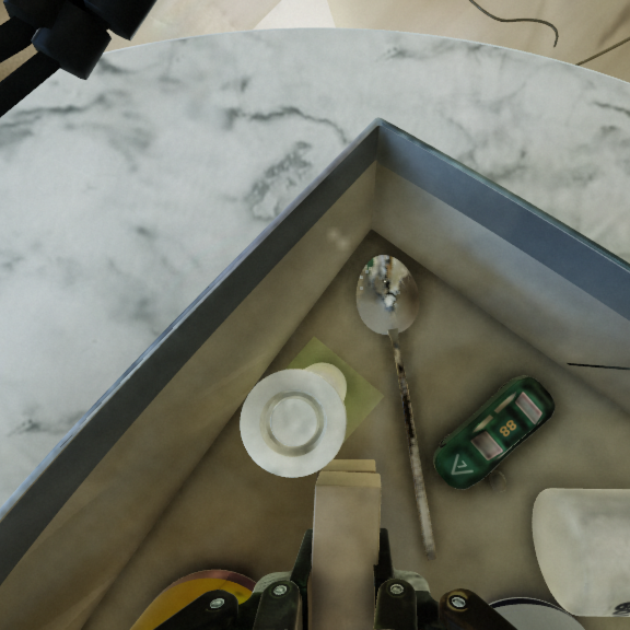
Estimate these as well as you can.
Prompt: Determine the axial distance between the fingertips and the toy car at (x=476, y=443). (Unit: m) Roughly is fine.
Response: 0.03 metres

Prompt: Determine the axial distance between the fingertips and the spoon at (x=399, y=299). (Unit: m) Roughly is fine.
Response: 0.04 metres

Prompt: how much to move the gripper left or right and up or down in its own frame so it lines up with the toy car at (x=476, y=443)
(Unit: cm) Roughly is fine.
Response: right: 7 centimetres, then up: 4 centimetres

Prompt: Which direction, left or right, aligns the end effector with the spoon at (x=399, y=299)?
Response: right

